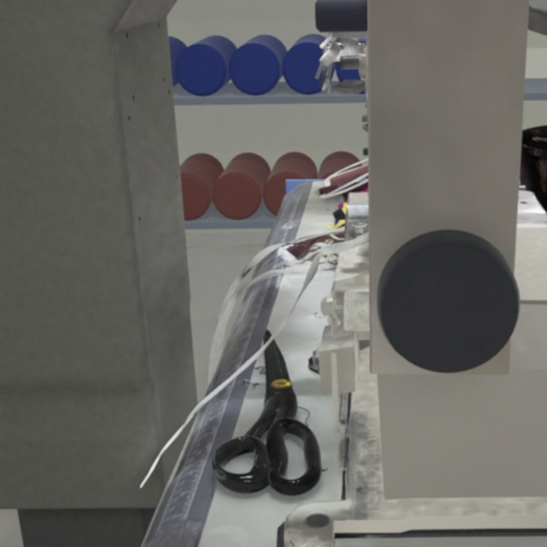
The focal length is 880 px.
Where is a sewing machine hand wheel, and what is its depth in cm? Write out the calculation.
Pixel: (432, 280)
Edges: (376, 301), (520, 301)
Span in the image = 520 - 376 = 144 px
Physical span: about 7.5 cm
Depth = focal length * physical span / span in the image = 880 * 7.5 / 144 = 45.8 cm
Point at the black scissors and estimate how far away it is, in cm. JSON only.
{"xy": [280, 383], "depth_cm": 68.4}
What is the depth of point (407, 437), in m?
0.52
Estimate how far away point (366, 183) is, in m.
1.26
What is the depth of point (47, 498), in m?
0.73
